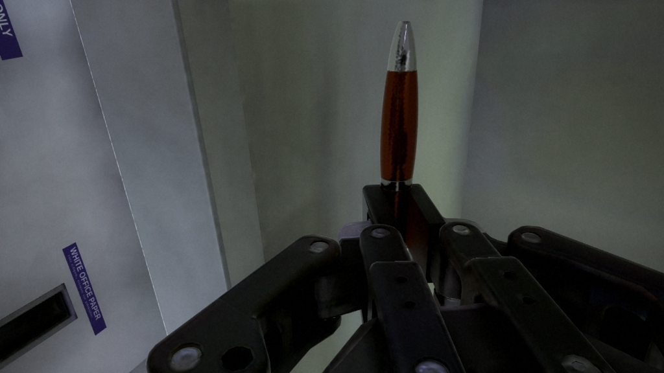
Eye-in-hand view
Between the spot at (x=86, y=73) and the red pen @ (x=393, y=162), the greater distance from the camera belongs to the spot at (x=86, y=73).
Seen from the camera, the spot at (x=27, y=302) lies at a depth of 62.2 cm.
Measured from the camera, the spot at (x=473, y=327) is 9.2 cm away.
